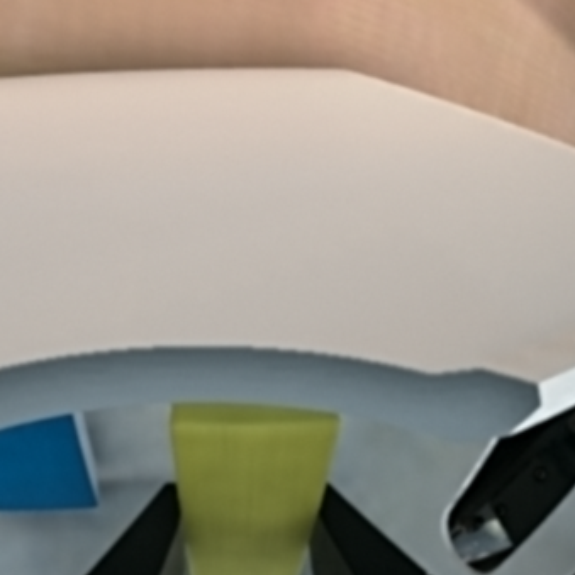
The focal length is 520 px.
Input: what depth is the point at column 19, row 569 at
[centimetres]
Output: 11.7 cm
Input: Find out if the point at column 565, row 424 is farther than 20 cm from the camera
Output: nope
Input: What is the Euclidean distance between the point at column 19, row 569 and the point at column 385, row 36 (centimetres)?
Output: 16.0 cm
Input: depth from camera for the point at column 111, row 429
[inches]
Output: 5.1 in
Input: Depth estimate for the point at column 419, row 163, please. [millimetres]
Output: 38 mm
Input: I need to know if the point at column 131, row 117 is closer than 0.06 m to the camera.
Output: yep
